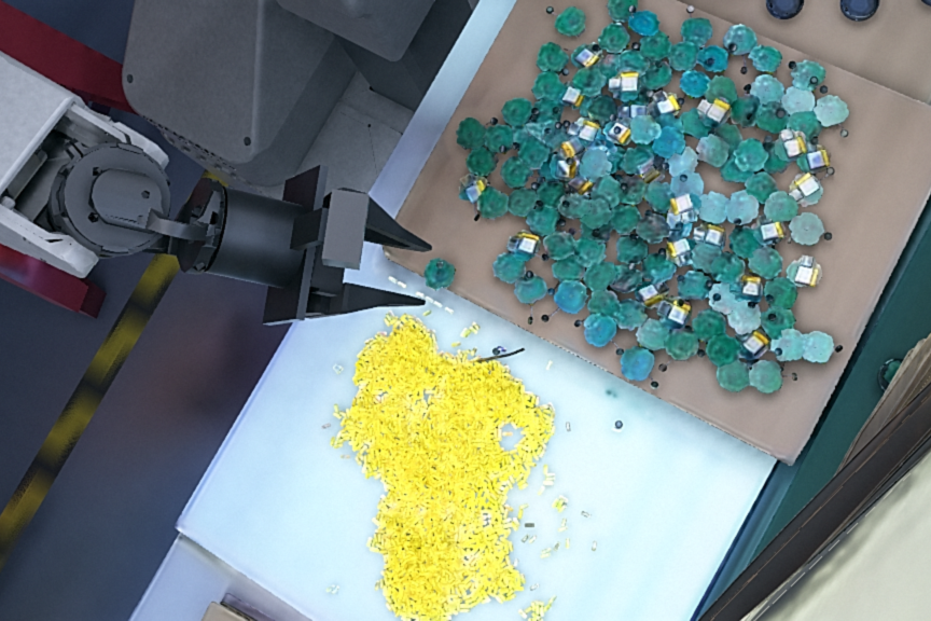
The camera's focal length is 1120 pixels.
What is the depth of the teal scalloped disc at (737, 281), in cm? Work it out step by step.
Actual span ≈ 4.1 cm
Opposite edges: (707, 286), (759, 278)
Apparent span = √((759 - 707)² + (286 - 278)²) = 53 px
Distance from the camera = focal length · actual span / apparent span = 1120 · 4.1 / 53 = 86.6 cm
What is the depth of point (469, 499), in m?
0.883
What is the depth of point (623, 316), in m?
0.854
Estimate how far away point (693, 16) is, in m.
0.897
